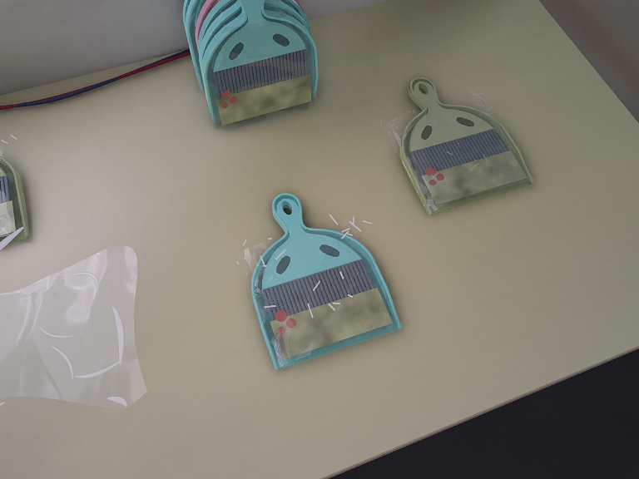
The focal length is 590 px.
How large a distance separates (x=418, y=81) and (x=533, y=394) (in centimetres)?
85.4

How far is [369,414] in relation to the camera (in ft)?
1.787

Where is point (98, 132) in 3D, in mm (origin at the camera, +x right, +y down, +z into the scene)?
(-259, -125, 697)

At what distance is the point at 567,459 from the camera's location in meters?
1.238

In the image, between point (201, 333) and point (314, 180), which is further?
point (314, 180)

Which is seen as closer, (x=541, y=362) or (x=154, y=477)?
(x=154, y=477)

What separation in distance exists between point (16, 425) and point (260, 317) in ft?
0.777

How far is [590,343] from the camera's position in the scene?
0.583 meters

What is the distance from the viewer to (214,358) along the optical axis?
56.7cm

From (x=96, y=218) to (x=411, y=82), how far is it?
1.317 ft

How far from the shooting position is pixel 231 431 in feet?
1.754

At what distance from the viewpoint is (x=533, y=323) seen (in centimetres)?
59.2

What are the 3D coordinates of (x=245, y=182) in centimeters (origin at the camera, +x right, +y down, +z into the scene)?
(-8.4, -6.4, 66.7)

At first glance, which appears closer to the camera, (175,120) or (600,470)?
(175,120)

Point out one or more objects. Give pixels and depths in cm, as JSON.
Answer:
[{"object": "empty clear bag", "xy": [66, 338], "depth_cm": 57.2}]

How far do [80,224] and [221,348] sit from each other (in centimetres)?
21.2

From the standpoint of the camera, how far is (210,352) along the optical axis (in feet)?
1.871

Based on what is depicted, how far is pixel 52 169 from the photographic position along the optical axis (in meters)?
0.670
